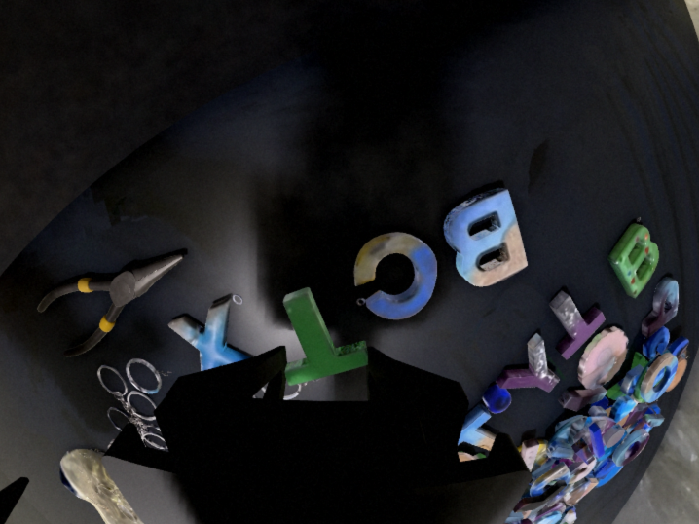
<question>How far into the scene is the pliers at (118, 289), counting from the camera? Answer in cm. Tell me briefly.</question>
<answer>15.9 cm.</answer>
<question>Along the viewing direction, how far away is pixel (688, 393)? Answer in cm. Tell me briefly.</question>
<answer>Pixel (688, 393) sits about 22.0 cm away.</answer>
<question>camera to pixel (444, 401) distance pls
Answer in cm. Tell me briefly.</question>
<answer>Estimated at 8.1 cm.</answer>
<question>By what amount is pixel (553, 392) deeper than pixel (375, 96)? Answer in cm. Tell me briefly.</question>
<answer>Something like 5.8 cm.</answer>
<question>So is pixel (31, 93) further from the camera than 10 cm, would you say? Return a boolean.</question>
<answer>False</answer>
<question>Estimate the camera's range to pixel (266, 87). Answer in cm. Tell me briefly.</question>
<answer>Roughly 14.3 cm.</answer>
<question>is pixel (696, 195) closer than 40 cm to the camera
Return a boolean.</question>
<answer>True</answer>
